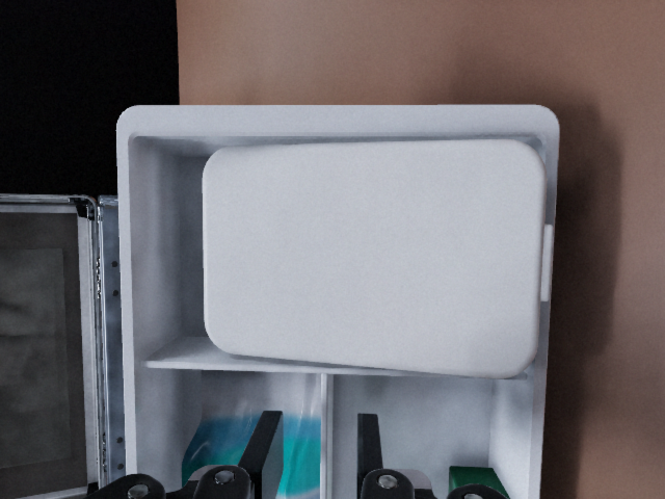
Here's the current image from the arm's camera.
Give me the fingertip distance to the spot at pixel [563, 339]. Use centimetres. Round it.
=> 9 cm away.
Tell me the end-effector-frame translation to the spot at pixel [255, 81]. Use centimetres. Round it.
=> To get to the spot at pixel [255, 81]: 7 cm left, 19 cm up and 25 cm forward.
need to line up on the spot at pixel [602, 135], how much each way
Use centimetres. Round it.
=> 9 cm right and 10 cm up to line up with the spot at pixel [602, 135].
